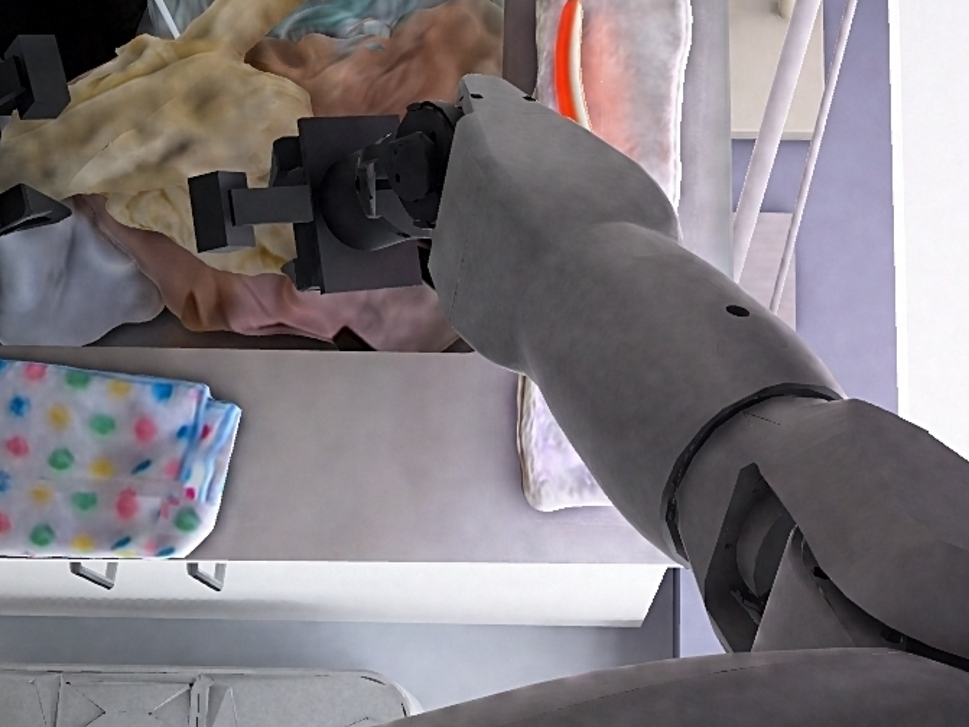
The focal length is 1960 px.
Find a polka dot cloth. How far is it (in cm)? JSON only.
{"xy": [44, 484], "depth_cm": 112.5}
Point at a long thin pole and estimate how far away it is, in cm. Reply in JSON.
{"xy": [768, 242], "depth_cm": 189.8}
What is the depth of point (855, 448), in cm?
70.4
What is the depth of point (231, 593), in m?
1.70
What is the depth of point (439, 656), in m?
1.95
